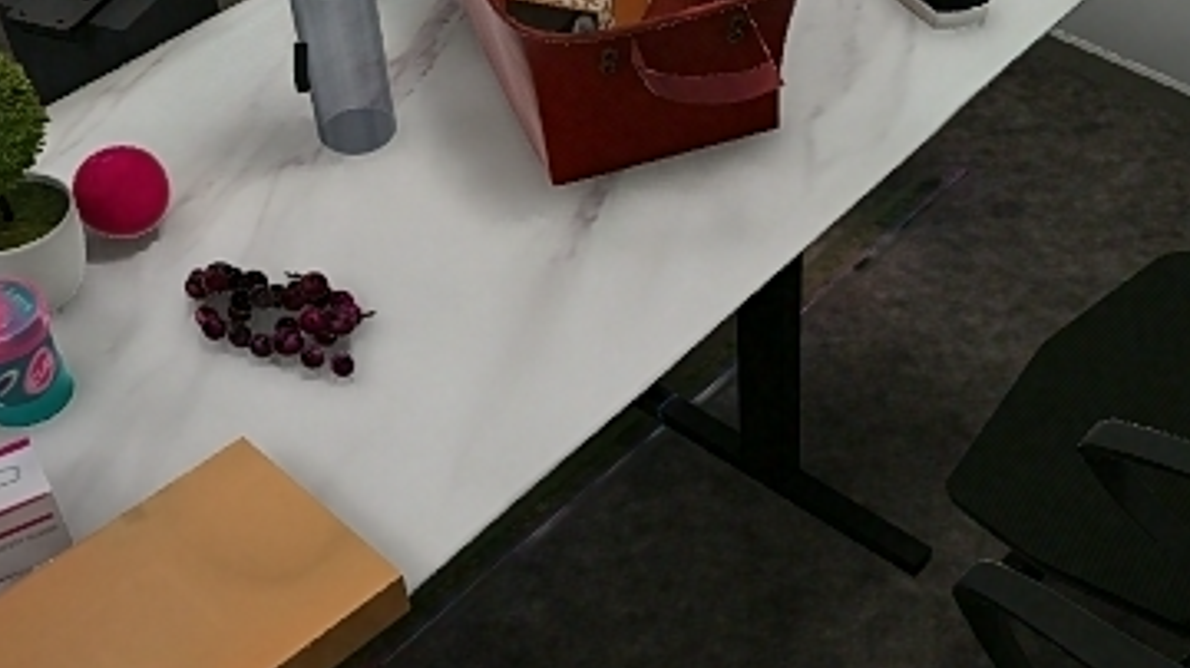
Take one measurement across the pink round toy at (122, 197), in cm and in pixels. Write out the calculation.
Physical size ≈ 7.3 cm
Edge pixels: (122, 145), (122, 237)
Size in pixels = 237 - 145 = 92 px
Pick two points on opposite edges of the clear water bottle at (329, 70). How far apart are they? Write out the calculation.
Physical size ≈ 7.8 cm
Edge pixels: (294, 76), (386, 61)
Size in pixels = √((386 - 294)² + (76 - 61)²) = 93 px
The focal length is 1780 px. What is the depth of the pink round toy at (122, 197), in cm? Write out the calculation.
Distance from the camera = focal length · physical size / size in pixels = 1780 · 7.3 / 92 = 141.2 cm
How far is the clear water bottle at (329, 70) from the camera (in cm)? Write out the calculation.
Distance from the camera = focal length · physical size / size in pixels = 1780 · 7.8 / 93 = 149.3 cm
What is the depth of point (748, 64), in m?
1.504
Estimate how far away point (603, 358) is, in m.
1.364
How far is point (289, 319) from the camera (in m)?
1.361
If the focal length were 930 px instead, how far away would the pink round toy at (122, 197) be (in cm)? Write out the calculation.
Distance from the camera = focal length · physical size / size in pixels = 930 · 7.3 / 92 = 73.8 cm
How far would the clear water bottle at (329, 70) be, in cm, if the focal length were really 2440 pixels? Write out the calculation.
Distance from the camera = focal length · physical size / size in pixels = 2440 · 7.8 / 93 = 204.6 cm
